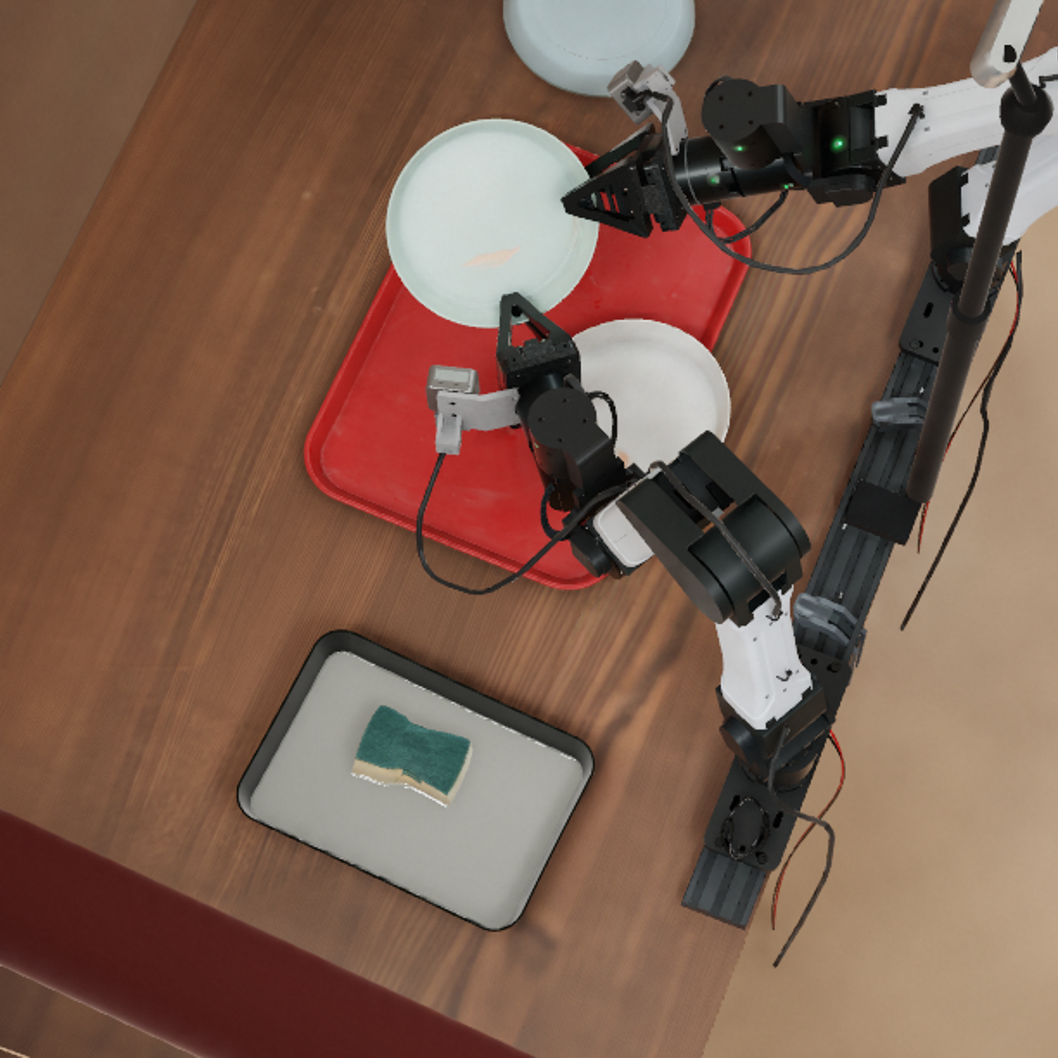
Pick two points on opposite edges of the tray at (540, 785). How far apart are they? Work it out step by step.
Real span ≈ 26.7 cm
Edge pixels: (276, 713), (556, 845)
Apparent span = sqrt((556 - 276)^2 + (845 - 713)^2) = 310 px
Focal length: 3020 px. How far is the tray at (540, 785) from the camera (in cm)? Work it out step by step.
Distance = focal length * real span / apparent span = 3020 * 26.7 / 310 = 260.1 cm
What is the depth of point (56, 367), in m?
2.721
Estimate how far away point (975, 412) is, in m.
3.645
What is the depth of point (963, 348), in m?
2.365
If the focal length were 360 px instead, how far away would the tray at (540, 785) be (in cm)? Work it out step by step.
Distance = focal length * real span / apparent span = 360 * 26.7 / 310 = 31.0 cm
